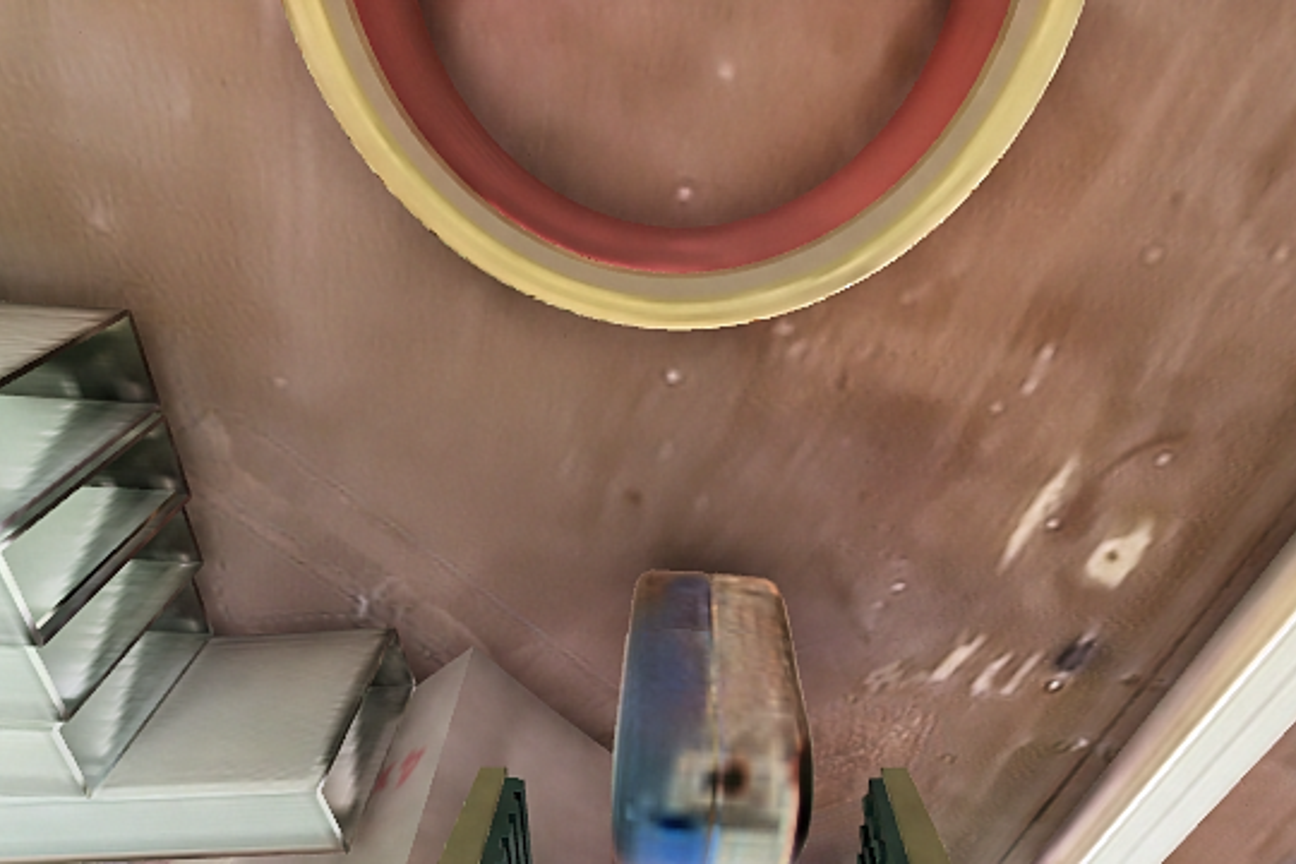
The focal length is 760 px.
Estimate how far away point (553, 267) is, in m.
0.10
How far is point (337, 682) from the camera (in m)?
0.15
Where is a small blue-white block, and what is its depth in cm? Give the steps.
Pixel: (690, 738)
Opposite edges: (616, 717), (808, 717)
Size in the image = 808 - 616 = 192 px
Physical size ≈ 2.8 cm
Distance = focal length * physical size / size in the image = 760 * 2.8 / 192 = 11.1 cm
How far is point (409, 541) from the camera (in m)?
0.16
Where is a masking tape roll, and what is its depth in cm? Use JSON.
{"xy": [946, 138], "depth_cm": 9.3}
